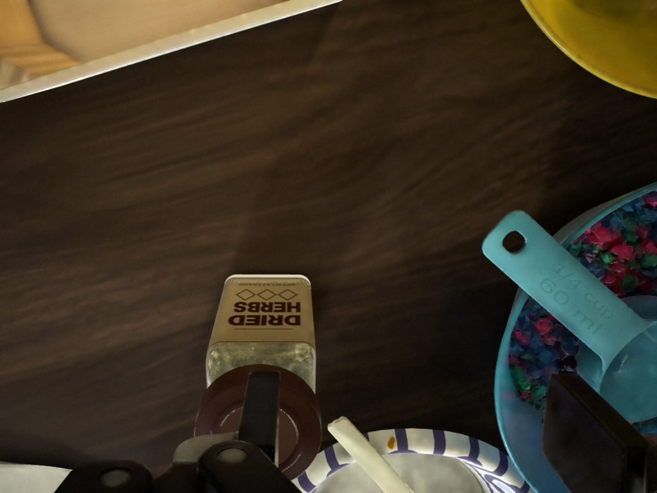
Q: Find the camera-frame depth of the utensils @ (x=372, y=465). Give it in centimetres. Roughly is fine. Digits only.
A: 31
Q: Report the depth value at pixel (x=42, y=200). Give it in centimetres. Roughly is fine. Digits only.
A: 31
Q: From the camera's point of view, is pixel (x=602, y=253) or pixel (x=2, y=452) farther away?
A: pixel (x=2, y=452)
